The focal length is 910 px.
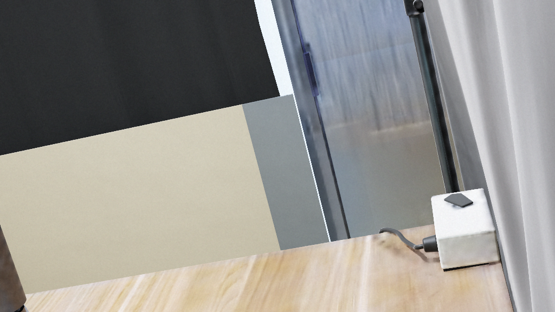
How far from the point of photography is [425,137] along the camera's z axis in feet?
8.160

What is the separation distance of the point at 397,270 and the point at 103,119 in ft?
4.988

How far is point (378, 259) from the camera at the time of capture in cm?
120.9

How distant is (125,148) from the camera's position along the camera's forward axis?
2.507 meters

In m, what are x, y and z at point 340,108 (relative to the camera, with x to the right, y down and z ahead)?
(0.172, -0.130, 2.488)

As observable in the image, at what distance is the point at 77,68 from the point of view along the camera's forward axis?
2.486 meters

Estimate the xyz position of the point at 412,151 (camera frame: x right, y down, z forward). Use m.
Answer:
(0.373, -0.011, 2.505)

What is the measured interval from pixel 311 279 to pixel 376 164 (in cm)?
135.7

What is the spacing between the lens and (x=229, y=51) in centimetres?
241.3

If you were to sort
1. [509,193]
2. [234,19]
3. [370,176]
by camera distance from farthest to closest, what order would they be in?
[370,176] → [234,19] → [509,193]

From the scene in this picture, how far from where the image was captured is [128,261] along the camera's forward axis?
8.600 ft

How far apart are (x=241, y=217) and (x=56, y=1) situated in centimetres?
77.3

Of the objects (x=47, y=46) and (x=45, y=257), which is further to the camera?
(x=45, y=257)

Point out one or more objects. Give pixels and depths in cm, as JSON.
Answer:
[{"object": "white box", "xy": [477, 233], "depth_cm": 110.5}]

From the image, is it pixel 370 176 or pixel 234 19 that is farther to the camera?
pixel 370 176

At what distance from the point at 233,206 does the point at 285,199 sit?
0.148m

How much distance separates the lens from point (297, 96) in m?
2.471

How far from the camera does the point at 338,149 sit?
2.528 meters
